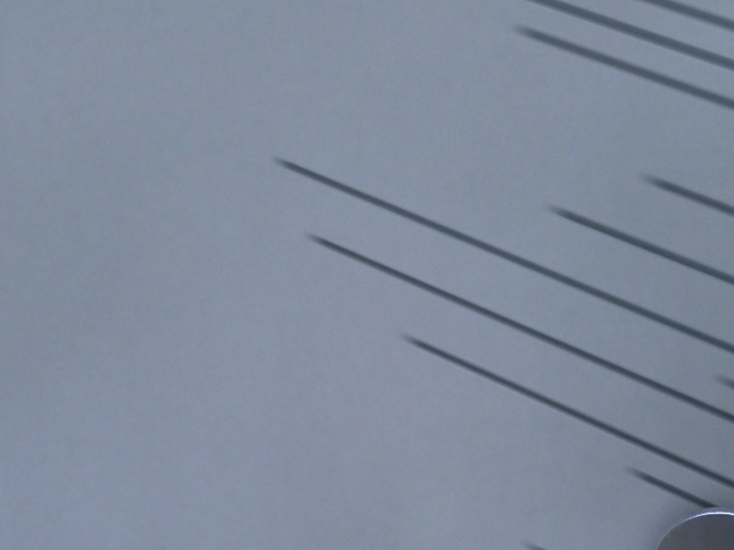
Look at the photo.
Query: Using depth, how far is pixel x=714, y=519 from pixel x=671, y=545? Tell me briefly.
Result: Straight-line distance, pixel x=714, y=519 to pixel x=671, y=545: 0.3 inches.
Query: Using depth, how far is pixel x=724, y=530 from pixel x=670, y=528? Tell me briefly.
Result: Straight-line distance, pixel x=724, y=530 to pixel x=670, y=528: 0.3 inches.
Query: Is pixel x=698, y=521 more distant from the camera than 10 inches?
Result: No.
